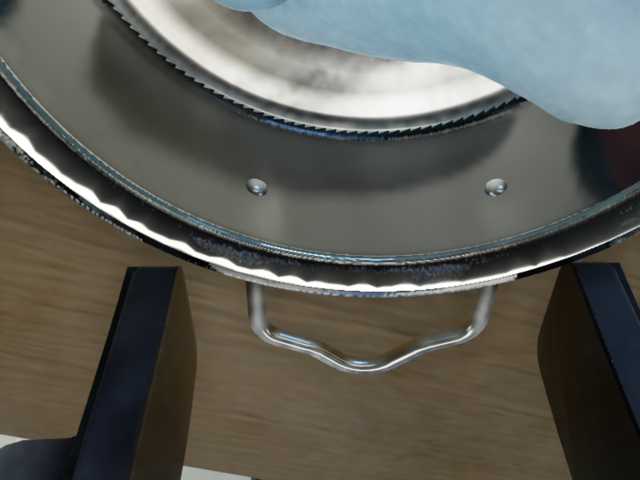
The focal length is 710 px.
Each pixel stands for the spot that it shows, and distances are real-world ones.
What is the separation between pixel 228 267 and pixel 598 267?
0.166 feet

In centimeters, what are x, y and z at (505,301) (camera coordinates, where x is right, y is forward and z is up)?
(3.7, 14.1, -1.2)

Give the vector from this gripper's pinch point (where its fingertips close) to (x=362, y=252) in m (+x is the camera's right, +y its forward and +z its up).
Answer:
(-0.002, -0.017, 0.006)

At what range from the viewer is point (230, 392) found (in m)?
0.16

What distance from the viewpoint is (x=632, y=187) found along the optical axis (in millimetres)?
85

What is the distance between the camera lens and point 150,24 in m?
0.10

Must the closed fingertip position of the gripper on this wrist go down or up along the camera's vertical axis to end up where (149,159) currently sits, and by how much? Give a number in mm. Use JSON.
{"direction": "up", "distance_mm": 18}

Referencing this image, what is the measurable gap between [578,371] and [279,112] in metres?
0.06

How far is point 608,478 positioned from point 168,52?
82mm

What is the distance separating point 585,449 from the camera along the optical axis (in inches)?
3.67

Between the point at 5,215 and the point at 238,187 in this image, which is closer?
the point at 238,187

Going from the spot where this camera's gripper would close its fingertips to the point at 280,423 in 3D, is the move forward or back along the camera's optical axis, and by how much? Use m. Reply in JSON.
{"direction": "forward", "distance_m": 0.058}

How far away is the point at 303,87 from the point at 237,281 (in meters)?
0.04

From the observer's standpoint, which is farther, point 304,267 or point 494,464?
point 494,464

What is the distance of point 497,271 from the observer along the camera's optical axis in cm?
9.2

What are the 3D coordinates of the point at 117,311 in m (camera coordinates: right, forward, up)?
(-0.027, 0.093, -0.009)

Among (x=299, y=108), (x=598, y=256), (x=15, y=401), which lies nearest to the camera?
(x=299, y=108)

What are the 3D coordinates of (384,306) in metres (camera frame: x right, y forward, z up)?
(0.013, 0.142, -0.013)

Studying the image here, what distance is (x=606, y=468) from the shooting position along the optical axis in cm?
8.7

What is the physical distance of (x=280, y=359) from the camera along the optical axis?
0.15 metres

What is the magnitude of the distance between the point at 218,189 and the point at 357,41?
3.4 cm

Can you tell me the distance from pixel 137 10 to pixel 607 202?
0.223 feet

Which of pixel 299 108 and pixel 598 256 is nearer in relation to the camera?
pixel 299 108

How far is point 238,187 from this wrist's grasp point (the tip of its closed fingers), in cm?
2.8

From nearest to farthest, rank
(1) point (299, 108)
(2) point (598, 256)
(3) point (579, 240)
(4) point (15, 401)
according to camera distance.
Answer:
1. (3) point (579, 240)
2. (1) point (299, 108)
3. (2) point (598, 256)
4. (4) point (15, 401)

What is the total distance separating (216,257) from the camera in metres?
0.09

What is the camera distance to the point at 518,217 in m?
0.09
